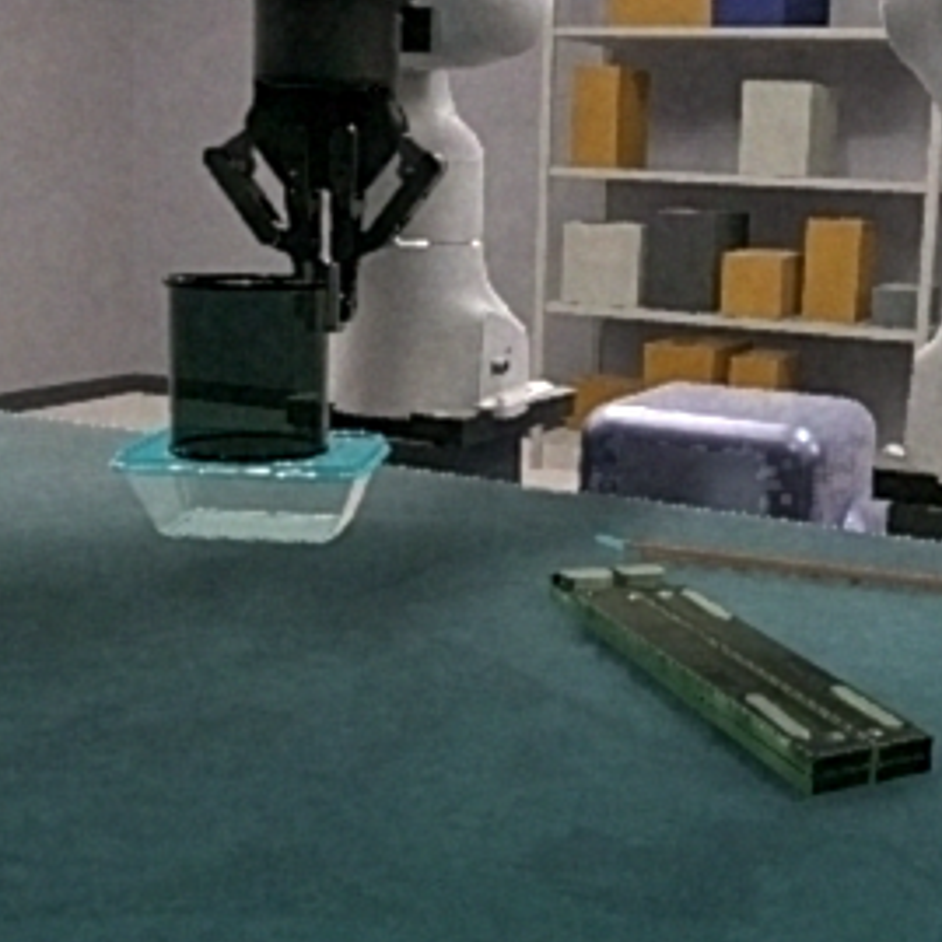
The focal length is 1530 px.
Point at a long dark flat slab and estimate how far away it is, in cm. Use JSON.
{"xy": [758, 691], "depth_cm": 61.5}
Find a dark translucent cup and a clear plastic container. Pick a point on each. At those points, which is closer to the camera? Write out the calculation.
Dark translucent cup: pixel (271, 337), depth ≈ 78.3 cm
Clear plastic container: pixel (299, 509), depth ≈ 86.1 cm
Depths: 78.3 < 86.1
Answer: dark translucent cup
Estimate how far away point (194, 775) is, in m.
0.55
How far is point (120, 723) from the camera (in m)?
0.59
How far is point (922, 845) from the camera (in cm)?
51.3
